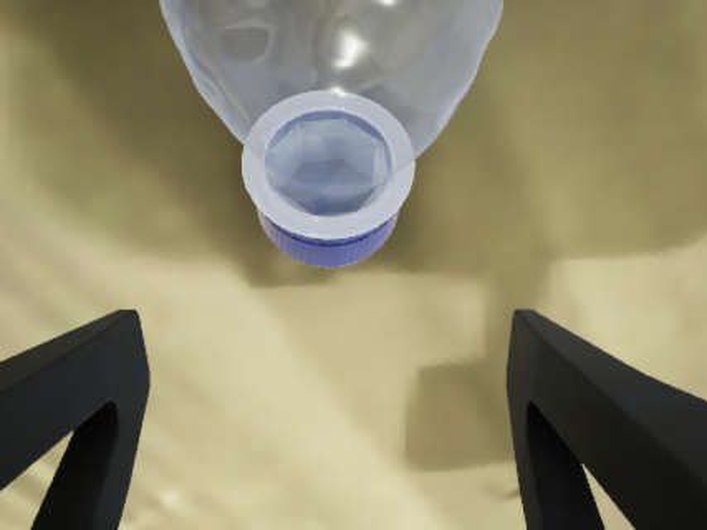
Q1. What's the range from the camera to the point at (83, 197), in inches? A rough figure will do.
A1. 6

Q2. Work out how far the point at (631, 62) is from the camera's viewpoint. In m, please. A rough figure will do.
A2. 0.16

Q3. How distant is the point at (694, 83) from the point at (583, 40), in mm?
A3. 31

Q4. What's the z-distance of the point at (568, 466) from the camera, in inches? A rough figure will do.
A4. 4

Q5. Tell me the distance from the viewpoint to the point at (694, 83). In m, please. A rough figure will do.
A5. 0.16

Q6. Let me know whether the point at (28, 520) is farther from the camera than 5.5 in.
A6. yes

